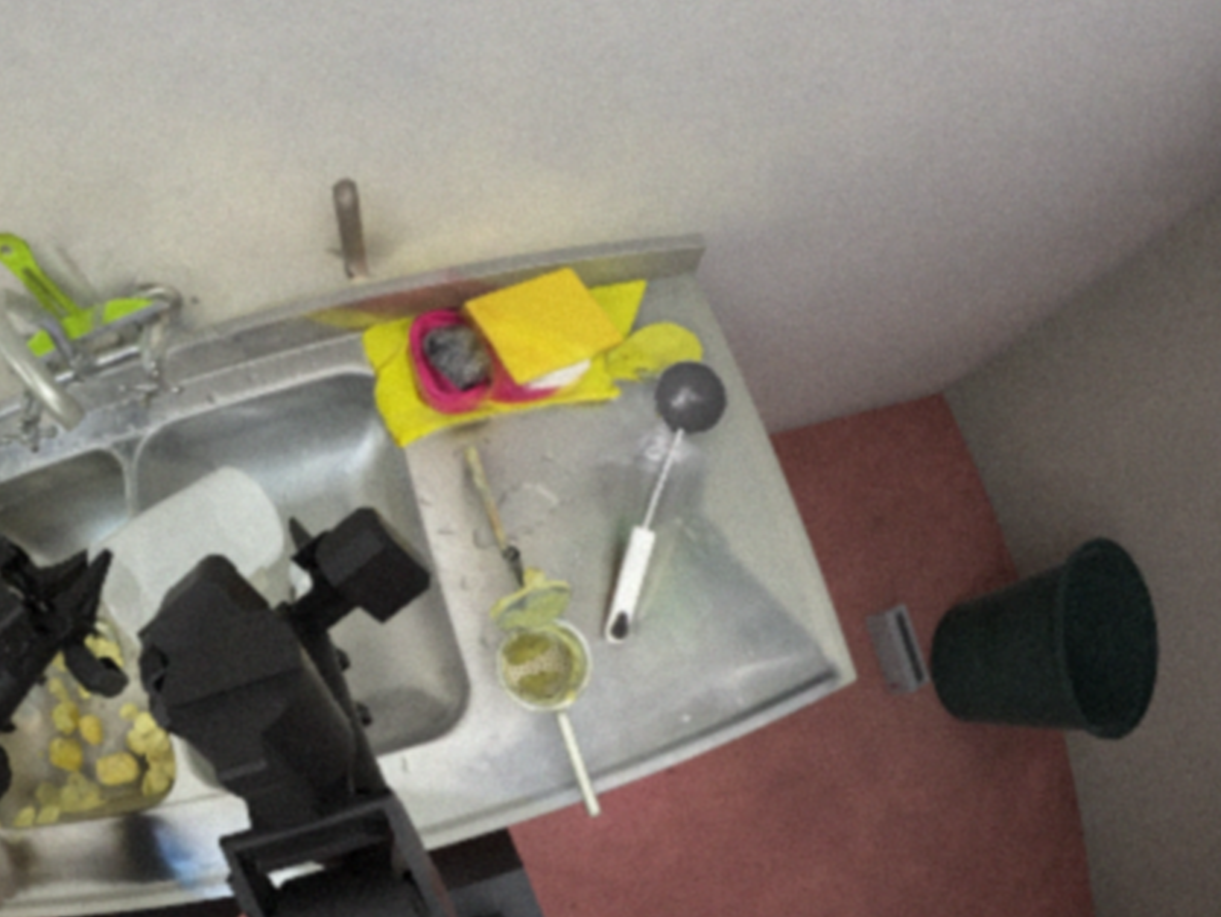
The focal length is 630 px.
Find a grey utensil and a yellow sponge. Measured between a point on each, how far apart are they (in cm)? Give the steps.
Grey utensil: at (687, 413), depth ≈ 72.3 cm
Yellow sponge: at (530, 316), depth ≈ 65.9 cm
Offset across the image ≈ 20.4 cm
Depth offset = 72.3 − 65.9 = 6.4 cm
Total distance = √(offset across the image² + depth offset²) = √(20.4² + 6.4²) = 21.4 cm
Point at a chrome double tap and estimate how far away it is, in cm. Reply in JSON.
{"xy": [141, 348], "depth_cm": 48.5}
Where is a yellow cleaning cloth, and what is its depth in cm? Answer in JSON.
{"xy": [392, 381], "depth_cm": 66.5}
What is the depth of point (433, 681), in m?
0.728
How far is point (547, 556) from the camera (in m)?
0.648
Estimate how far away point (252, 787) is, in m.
0.169
